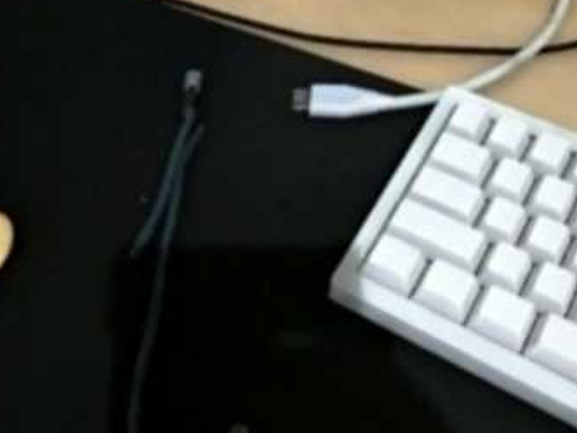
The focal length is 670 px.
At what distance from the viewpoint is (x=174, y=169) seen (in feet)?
1.071

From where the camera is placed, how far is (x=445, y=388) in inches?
10.42

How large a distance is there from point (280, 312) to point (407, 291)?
56 mm

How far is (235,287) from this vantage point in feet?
0.971

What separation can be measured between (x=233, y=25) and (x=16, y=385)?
0.772 feet

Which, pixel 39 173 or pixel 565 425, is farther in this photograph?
pixel 39 173

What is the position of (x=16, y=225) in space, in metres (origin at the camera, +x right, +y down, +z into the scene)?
(-0.125, 0.004, 0.321)

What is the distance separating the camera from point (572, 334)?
244 mm

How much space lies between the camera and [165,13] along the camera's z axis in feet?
1.338

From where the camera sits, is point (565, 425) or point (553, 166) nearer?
point (565, 425)

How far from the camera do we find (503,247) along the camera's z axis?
26.4cm

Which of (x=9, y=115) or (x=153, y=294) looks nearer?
(x=153, y=294)

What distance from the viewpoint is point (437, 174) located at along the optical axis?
285mm

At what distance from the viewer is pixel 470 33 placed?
1.289 ft

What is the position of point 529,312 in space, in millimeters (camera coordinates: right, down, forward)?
(92, 36, 250)

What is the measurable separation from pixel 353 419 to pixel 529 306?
0.264 ft

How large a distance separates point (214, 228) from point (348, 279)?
7.4 cm
